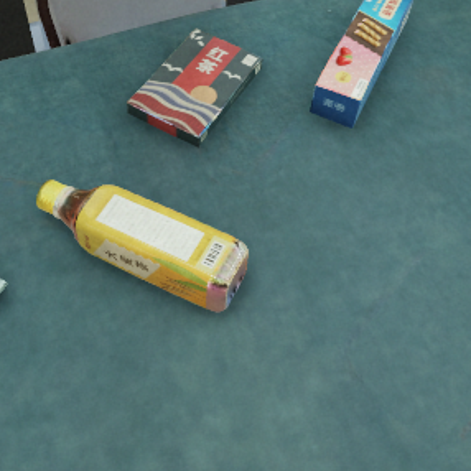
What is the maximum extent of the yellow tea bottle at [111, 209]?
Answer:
about 7.6 inches
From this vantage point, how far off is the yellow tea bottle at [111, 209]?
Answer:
about 25.7 inches
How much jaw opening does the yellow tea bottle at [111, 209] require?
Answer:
about 2.8 inches
